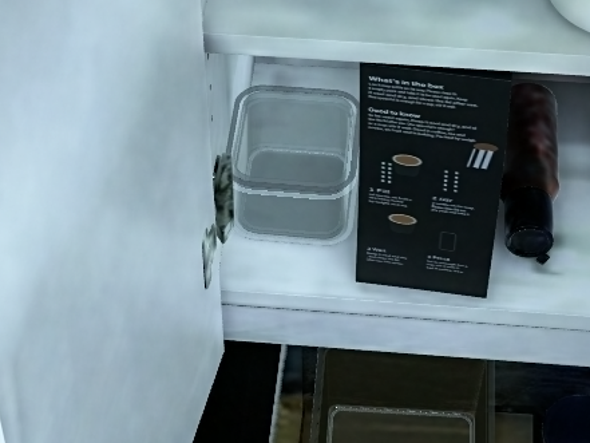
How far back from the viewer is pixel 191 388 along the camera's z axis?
1489 mm

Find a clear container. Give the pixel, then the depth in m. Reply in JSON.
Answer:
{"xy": [277, 155], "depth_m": 1.647}

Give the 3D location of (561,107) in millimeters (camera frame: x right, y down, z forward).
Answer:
(238, -101, 1685)

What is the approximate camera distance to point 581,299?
1.535 meters

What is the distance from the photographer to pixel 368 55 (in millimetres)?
1343

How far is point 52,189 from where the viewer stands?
1.046 metres

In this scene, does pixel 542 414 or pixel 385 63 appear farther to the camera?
pixel 542 414

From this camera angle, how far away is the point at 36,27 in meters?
0.973

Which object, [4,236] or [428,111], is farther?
[428,111]

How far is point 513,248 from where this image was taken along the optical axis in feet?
5.088

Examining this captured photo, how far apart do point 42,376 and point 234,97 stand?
1.811 feet

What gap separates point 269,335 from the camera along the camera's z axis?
5.198ft

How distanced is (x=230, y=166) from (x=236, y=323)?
0.143m

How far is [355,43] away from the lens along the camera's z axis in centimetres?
133.6

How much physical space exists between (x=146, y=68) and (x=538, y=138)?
0.494 metres

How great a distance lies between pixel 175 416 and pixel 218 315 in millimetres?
122

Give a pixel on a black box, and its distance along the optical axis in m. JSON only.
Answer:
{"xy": [402, 238], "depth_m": 1.495}

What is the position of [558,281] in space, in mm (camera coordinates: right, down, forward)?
(216, 49, 1548)

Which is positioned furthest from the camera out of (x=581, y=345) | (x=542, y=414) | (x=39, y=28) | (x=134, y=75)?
(x=542, y=414)
